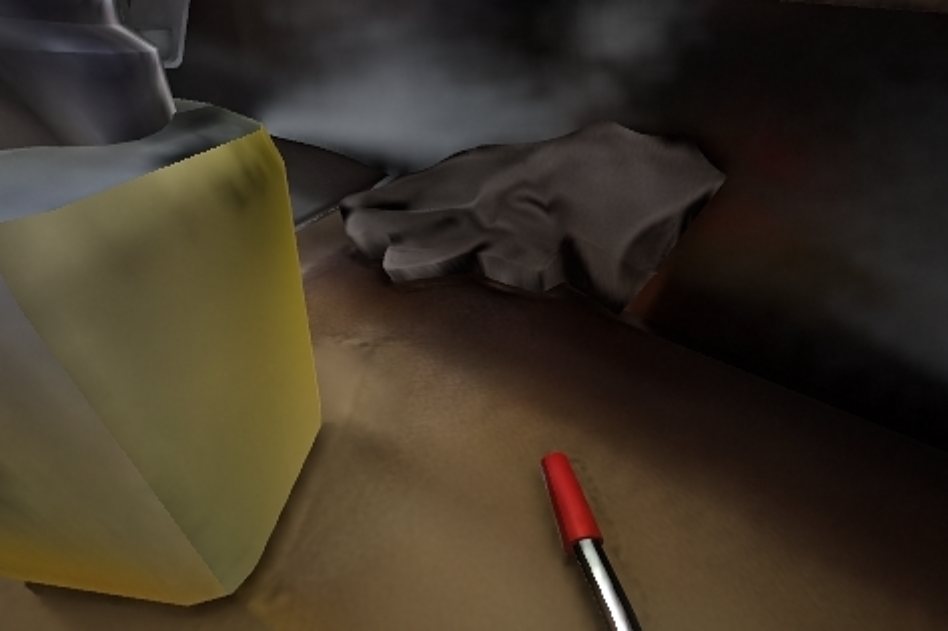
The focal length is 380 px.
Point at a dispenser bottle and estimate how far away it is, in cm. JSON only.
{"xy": [93, 291], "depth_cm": 3.5}
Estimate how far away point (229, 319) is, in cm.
5.5
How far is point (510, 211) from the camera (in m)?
0.179
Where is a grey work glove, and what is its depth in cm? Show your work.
Location: (530, 223)
Opposite edges: (387, 182), (687, 228)
Span in the image = √((687 - 387)² + (228 - 182)²) = 304 px
True span ≈ 14.3 cm
Depth = focal length · true span / span in the image = 380 · 14.3 / 304 = 17.9 cm
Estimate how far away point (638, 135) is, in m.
0.153
